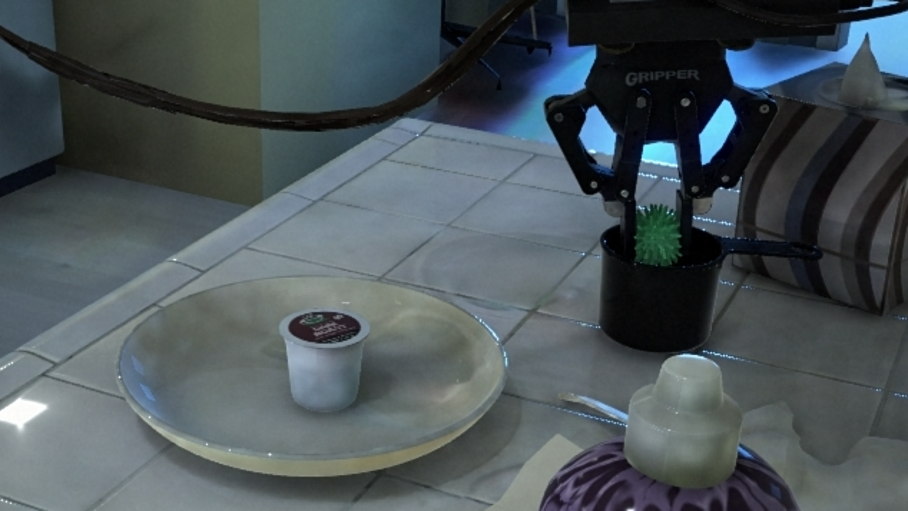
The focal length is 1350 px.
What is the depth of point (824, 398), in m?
0.791
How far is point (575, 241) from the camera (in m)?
1.003
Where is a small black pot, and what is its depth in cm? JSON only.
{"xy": [662, 309], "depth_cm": 82.0}
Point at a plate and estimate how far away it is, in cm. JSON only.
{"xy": [206, 400], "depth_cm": 76.3}
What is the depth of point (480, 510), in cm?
68.0
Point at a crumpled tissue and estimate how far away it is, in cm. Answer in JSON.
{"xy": [901, 480], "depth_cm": 65.0}
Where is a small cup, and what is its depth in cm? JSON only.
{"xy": [318, 354], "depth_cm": 73.2}
